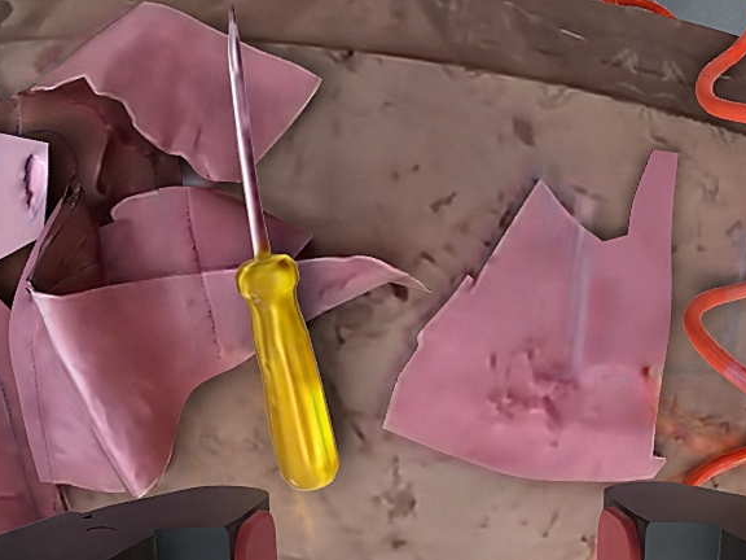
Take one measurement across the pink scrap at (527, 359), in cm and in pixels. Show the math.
Real size: about 12.6 cm
Opposite edges: (523, 478), (533, 186)
Apparent size = sqrt((533 - 523)^2 + (478 - 186)^2) = 292 px
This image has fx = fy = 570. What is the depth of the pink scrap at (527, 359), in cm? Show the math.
Depth = focal length * real size / apparent size = 570 * 12.6 / 292 = 24.6 cm
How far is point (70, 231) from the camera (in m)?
0.186
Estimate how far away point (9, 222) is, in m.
0.208
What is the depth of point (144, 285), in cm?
20.4
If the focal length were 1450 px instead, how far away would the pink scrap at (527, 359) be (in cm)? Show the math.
Depth = focal length * real size / apparent size = 1450 * 12.6 / 292 = 62.6 cm
